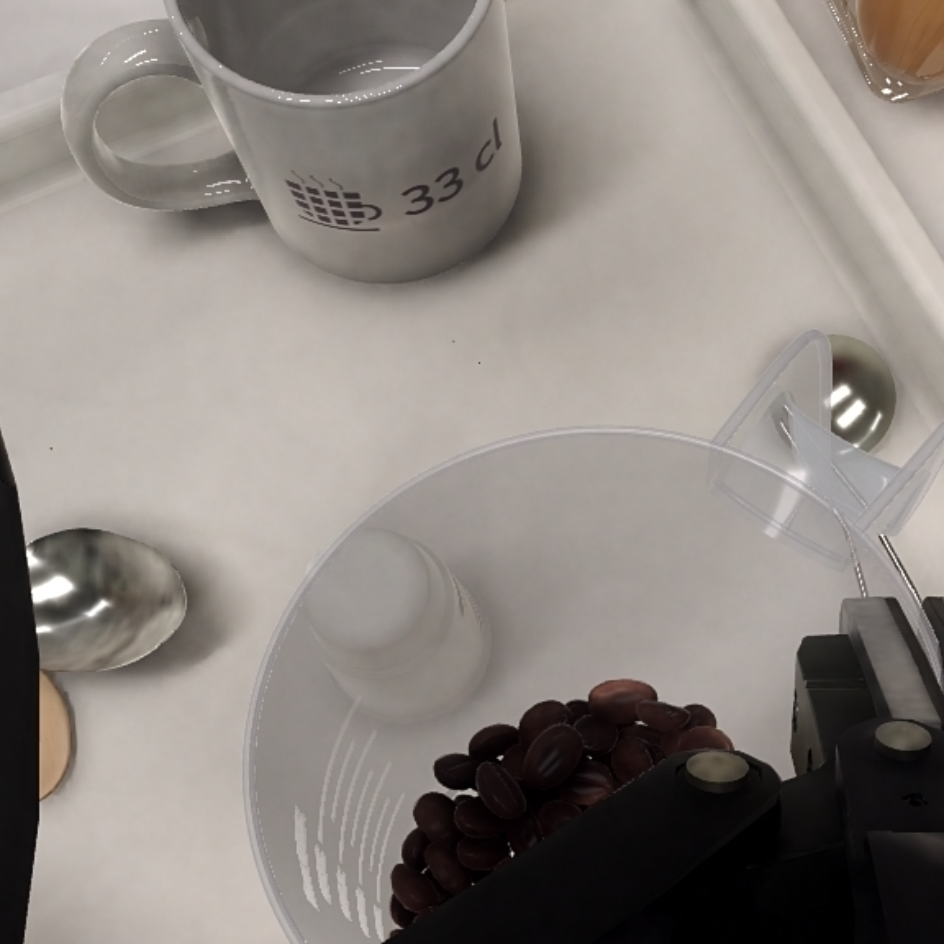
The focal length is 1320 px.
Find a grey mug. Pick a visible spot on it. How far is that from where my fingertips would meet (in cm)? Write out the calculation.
Where the fingertips would meet: at (899, 671), depth ≈ 17.1 cm
Grey mug: at (385, 187), depth ≈ 34.3 cm
Ahead = object depth - fingertip depth = 34.3 - 17.1 = 17.2 cm
Right of the fingertips ≈ -10.2 cm
Down from the fingertips ≈ -10.0 cm
Straight-line distance = √(ahead² + right² + down²) = √(17.2² + (-10.2)² + (-10.0)²) = 22.4 cm
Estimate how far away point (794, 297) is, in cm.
39.9
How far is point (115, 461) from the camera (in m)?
0.376
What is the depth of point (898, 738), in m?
0.123
